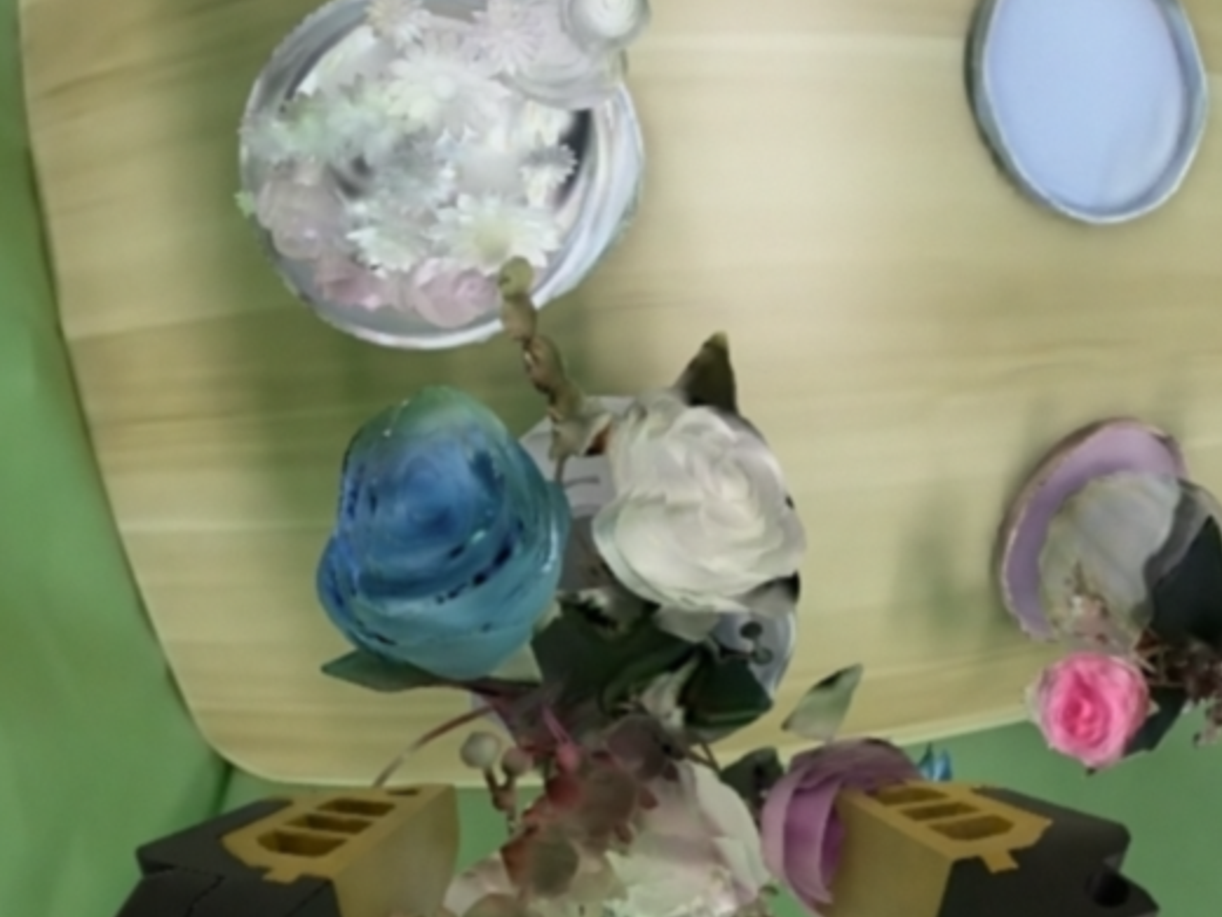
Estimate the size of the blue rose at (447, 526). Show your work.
Real size ≈ 4.1 cm
Opposite edges: (421, 668), (471, 396)
Size in pixels = √((471 - 421)² + (668 - 396)²) = 277 px
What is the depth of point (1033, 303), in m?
0.274
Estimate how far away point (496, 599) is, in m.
0.100
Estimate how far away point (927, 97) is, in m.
0.246
